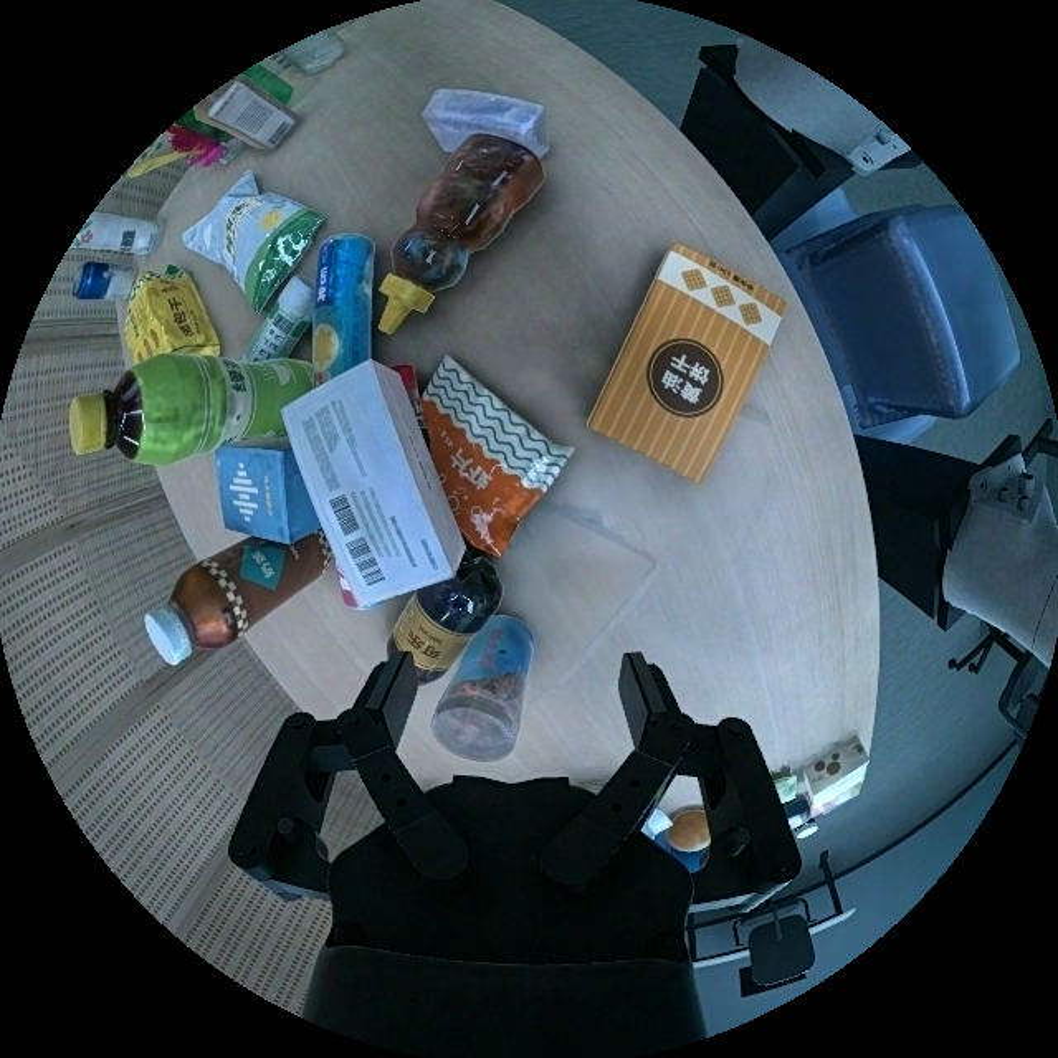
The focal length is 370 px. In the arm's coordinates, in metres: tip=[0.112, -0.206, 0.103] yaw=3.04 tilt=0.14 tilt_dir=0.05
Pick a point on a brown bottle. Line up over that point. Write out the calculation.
Brown bottle: at (457, 223)
Where the gripper would land: (548, 545)
Gap right in the picture ~ -0.054 m
Gap up in the picture ~ 0.224 m
Picture right, in the arm's axes = (cos(yaw), sin(yaw)) = (cos(3.04), sin(3.04)) = (-0.995, 0.101)
Picture up, in the arm's axes = (-sin(yaw), cos(yaw)) = (-0.101, -0.995)
Move = gap right * picture right + gap up * picture up = -0.054 * (-0.995, 0.101) + 0.224 * (-0.101, -0.995) = (0.031, -0.228) m
Target = tip + move = (0.112, -0.206) + (0.031, -0.228) = (0.143, -0.434) m
Distance to move = sqrt(0.031**2 + (-0.228)**2) = 0.230 m
Lined up to begin with (within 0.02 m)? 0.230 >= 0.02, so no
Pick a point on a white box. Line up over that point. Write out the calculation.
White box: at (377, 543)
Where the gripper would land: (548, 545)
Gap right in the picture ~ -0.084 m
Gap up in the picture ~ 0.033 m
Picture right, in the arm's axes = (cos(yaw), sin(yaw)) = (cos(3.04), sin(3.04)) = (-0.995, 0.101)
Picture up, in the arm's axes = (-sin(yaw), cos(yaw)) = (-0.101, -0.995)
Move = gap right * picture right + gap up * picture up = -0.084 * (-0.995, 0.101) + 0.033 * (-0.101, -0.995) = (0.080, -0.041) m
Target = tip + move = (0.112, -0.206) + (0.080, -0.041) = (0.192, -0.247) m
Distance to move = sqrt(0.080**2 + (-0.041)**2) = 0.090 m
Lined up to begin with (within 0.02 m)? 0.090 >= 0.02, so no
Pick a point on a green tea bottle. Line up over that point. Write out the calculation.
Green tea bottle: at (185, 390)
Where the gripper would land: (548, 545)
Gap right in the picture ~ -0.175 m
Gap up in the picture ~ 0.128 m
Picture right, in the arm's axes = (cos(yaw), sin(yaw)) = (cos(3.04), sin(3.04)) = (-0.995, 0.101)
Picture up, in the arm's axes = (-sin(yaw), cos(yaw)) = (-0.101, -0.995)
Move = gap right * picture right + gap up * picture up = -0.175 * (-0.995, 0.101) + 0.128 * (-0.101, -0.995) = (0.161, -0.145) m
Target = tip + move = (0.112, -0.206) + (0.161, -0.145) = (0.273, -0.351) m
Distance to move = sqrt(0.161**2 + (-0.145)**2) = 0.217 m
Lined up to begin with (within 0.02 m)? 0.217 >= 0.02, so no
